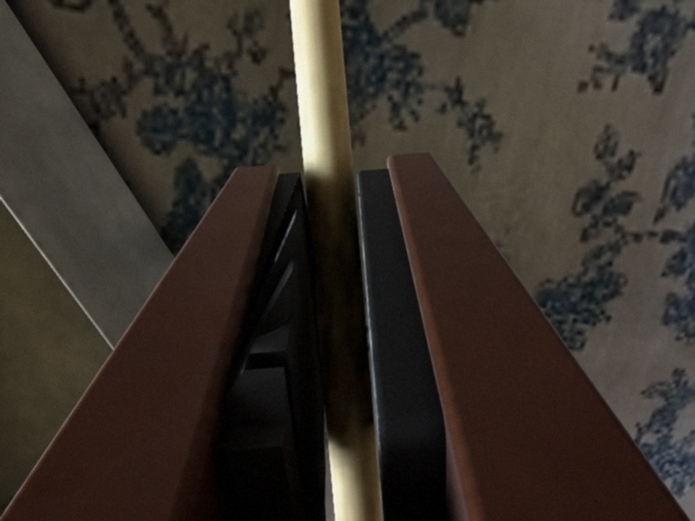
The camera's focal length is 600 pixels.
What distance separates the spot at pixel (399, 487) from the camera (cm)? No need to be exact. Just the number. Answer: 3
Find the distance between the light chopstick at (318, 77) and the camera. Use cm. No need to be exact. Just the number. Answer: 6
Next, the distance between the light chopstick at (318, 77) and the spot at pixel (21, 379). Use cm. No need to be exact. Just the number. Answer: 16
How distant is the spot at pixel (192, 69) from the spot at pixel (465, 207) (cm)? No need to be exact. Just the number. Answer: 13
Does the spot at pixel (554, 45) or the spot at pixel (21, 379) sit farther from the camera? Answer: spot at pixel (21, 379)
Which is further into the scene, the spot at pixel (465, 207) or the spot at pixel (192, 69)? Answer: spot at pixel (192, 69)
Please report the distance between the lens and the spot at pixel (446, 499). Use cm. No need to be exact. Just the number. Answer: 3
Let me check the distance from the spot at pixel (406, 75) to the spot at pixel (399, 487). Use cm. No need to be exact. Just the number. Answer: 14
